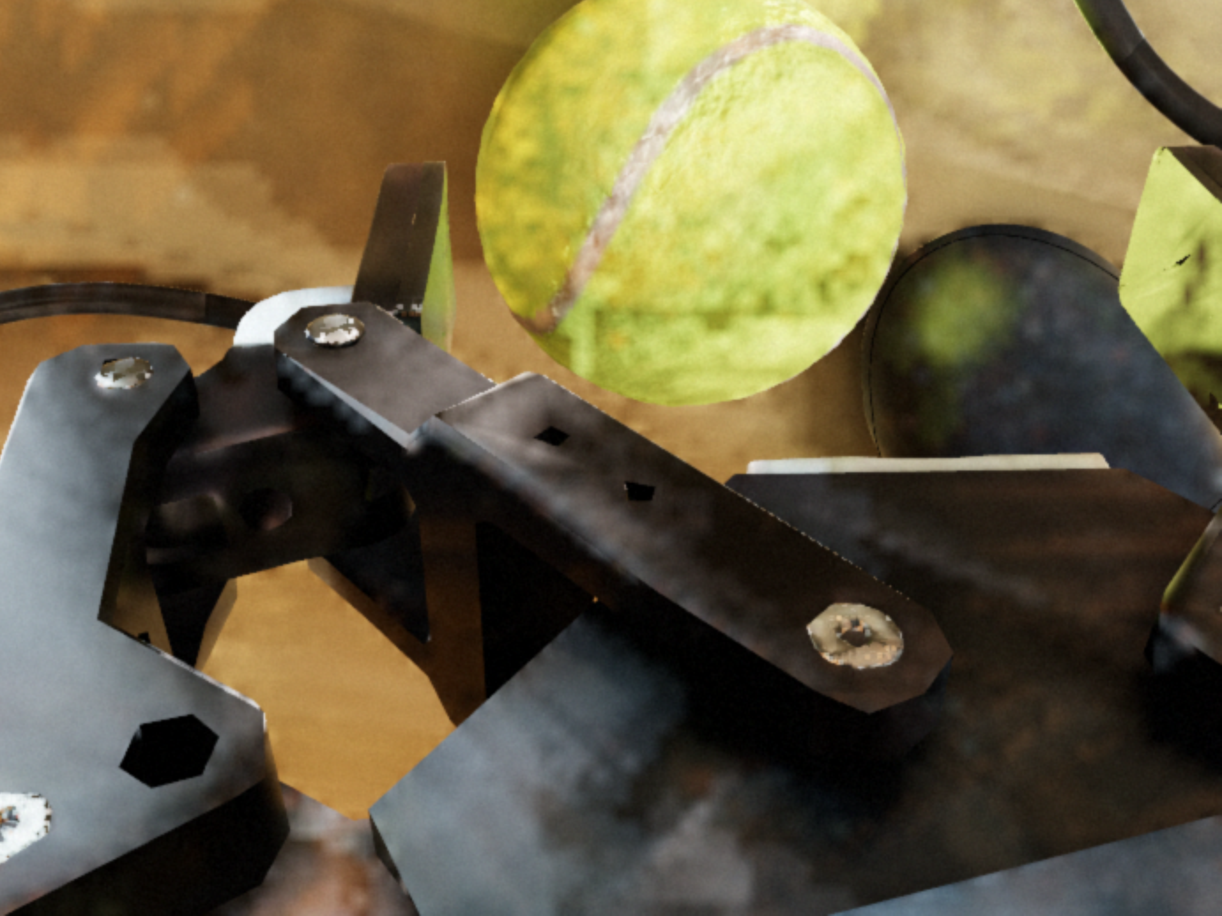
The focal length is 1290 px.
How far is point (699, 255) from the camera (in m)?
0.162
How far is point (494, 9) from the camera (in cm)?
20.3
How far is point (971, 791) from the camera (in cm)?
7.6
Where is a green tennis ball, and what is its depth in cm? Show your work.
Position in the image: (669, 223)
Edge pixels: (475, 203), (906, 172)
Span in pixels = √((906 − 475)² + (203 − 172)²) = 432 px
Real span ≈ 5.9 cm
Distance from the camera = focal length × real span ÷ span in pixels = 1290 × 5.9 ÷ 432 = 17.6 cm
